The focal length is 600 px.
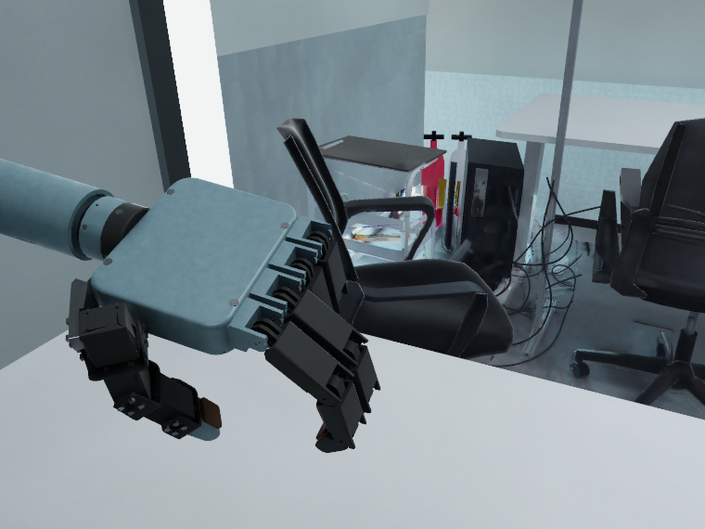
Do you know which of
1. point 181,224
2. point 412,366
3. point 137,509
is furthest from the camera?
point 412,366

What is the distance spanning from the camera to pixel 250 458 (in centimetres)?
77.3

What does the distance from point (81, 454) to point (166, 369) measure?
0.187 metres

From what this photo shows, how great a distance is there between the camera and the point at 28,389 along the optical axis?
3.015ft

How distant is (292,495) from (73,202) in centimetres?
46.7

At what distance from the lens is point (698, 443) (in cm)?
76.0

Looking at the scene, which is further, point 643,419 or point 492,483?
point 643,419

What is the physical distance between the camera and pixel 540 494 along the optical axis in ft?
2.293

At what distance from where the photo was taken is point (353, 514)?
2.250ft

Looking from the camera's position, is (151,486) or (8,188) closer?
(8,188)

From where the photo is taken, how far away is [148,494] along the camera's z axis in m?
0.727

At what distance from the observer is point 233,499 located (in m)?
0.714

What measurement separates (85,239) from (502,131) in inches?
78.77

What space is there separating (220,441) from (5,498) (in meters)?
0.250

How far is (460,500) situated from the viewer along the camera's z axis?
2.284 ft

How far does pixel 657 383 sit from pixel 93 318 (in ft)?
6.358

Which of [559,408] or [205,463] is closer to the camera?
[205,463]

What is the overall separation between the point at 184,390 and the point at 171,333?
0.063 m

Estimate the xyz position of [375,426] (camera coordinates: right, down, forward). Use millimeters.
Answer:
(31, 219, 815)

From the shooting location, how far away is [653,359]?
6.509 feet

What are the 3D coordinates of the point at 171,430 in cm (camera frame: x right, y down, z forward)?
(-11.3, 10.4, 38.4)

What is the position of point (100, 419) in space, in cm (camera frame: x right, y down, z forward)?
(-34.8, 21.4, 85.2)

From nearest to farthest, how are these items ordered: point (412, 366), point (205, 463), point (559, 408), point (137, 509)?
point (137, 509), point (205, 463), point (559, 408), point (412, 366)
